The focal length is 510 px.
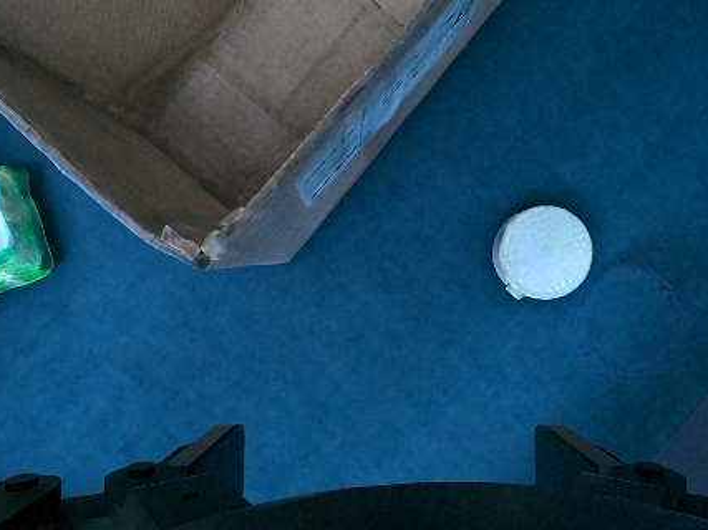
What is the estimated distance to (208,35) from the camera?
0.32 meters

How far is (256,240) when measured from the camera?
0.21m

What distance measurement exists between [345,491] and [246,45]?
345 millimetres

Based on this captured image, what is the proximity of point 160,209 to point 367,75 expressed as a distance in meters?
0.10

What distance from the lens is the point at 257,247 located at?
22.5 centimetres

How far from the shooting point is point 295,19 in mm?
325

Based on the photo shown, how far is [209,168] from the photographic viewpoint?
324 millimetres

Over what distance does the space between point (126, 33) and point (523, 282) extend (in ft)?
0.83

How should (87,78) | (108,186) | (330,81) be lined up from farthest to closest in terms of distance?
(330,81), (87,78), (108,186)

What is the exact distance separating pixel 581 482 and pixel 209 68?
32.0 cm

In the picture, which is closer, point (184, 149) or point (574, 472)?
point (574, 472)

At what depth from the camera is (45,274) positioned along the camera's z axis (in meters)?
0.33

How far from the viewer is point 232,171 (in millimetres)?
323

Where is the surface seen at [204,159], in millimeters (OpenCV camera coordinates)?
(-93, -66, 324)

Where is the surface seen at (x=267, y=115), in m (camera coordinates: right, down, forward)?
(-0.054, -0.094, 0.323)

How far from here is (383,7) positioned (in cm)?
31.9
